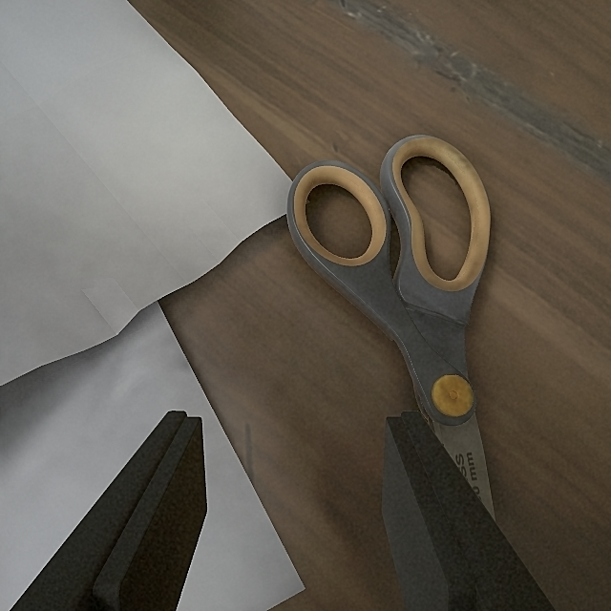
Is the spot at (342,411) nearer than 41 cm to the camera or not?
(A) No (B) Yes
B

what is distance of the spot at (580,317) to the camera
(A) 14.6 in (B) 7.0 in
B

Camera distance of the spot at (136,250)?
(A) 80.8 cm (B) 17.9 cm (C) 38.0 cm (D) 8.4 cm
B

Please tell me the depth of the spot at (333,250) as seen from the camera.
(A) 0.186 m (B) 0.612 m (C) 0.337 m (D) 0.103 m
A

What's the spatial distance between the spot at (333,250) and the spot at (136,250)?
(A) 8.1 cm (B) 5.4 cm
A

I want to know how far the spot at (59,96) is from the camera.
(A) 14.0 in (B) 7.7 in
B

